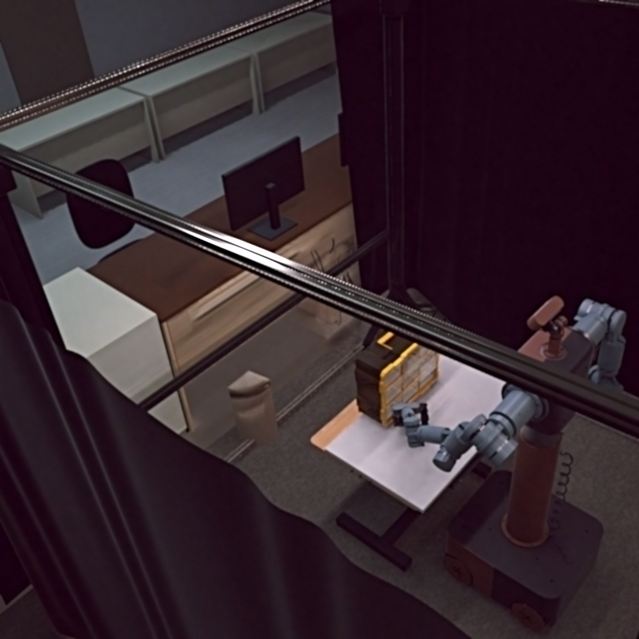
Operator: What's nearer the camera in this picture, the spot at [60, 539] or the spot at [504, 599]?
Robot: the spot at [60, 539]
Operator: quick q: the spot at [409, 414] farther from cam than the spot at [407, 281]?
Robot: no
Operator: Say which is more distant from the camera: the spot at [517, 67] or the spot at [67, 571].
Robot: the spot at [517, 67]
